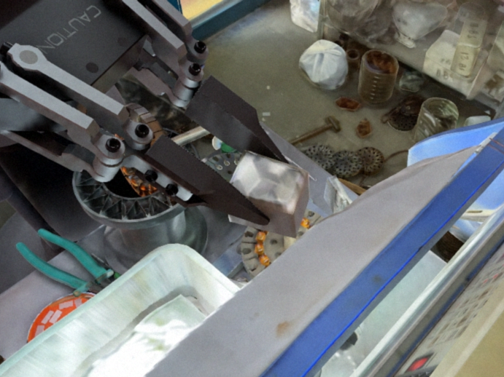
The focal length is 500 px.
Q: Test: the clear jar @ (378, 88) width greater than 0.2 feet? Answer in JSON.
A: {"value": true}
